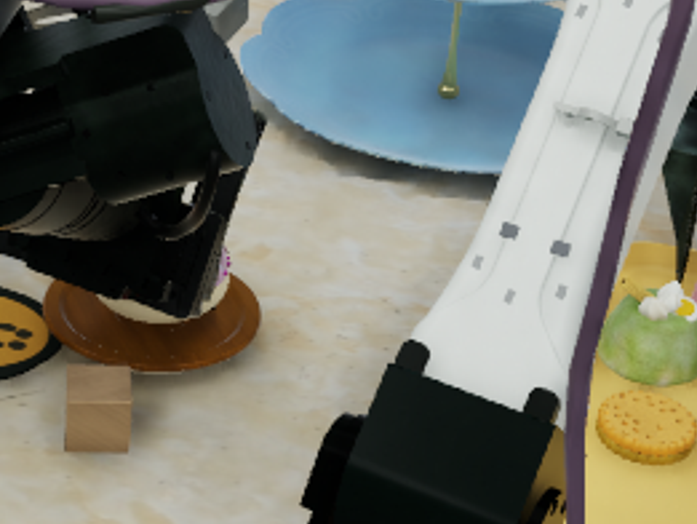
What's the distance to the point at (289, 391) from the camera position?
~992 mm

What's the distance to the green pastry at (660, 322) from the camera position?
~1015 mm

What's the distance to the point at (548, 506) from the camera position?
~717 mm

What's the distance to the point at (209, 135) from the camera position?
~783 mm

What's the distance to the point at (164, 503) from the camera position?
~908 mm

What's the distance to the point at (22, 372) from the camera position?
~978 mm

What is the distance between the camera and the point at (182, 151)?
~788 mm

